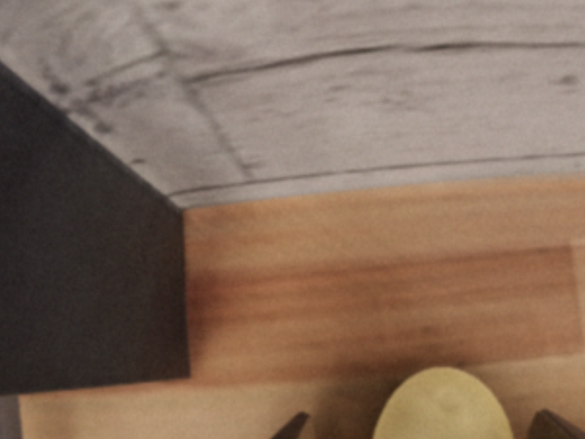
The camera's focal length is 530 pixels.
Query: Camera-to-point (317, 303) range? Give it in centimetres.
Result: About 13.3 centimetres
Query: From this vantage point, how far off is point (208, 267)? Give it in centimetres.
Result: About 14.0 centimetres
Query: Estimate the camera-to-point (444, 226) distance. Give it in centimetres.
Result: About 13.3 centimetres
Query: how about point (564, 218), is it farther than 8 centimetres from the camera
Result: Yes
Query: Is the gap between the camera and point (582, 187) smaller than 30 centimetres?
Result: Yes
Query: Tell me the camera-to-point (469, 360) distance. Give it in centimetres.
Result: About 12.3 centimetres
